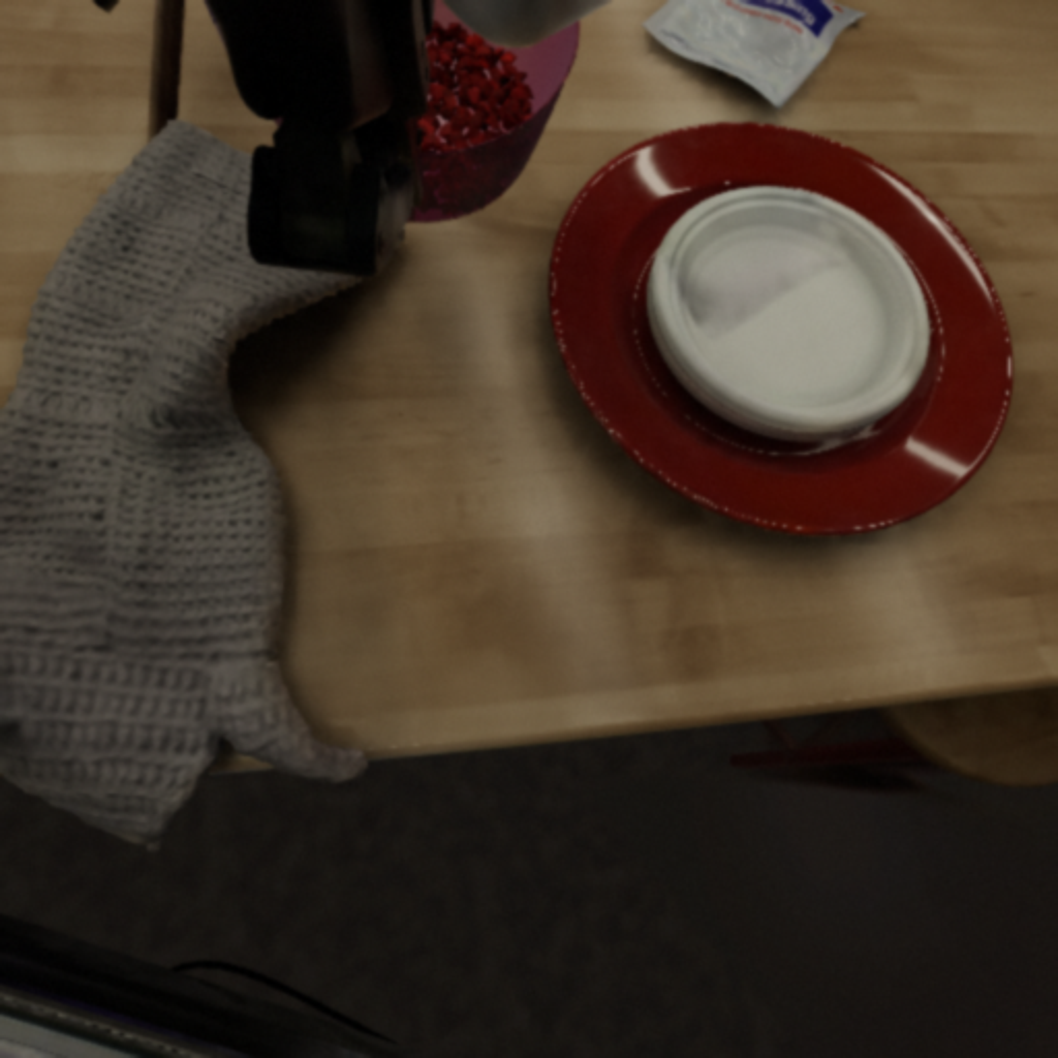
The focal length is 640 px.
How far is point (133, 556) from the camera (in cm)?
26.8
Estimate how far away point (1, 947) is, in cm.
36.4
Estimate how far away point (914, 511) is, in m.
0.32
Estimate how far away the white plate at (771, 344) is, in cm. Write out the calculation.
True size ≈ 15.2 cm
Opposite edges: (658, 250), (918, 380)
Apparent size = √((918 − 658)² + (380 − 250)²) = 291 px
Depth = focal length × true size / apparent size = 640 × 15.2 / 291 = 33.4 cm
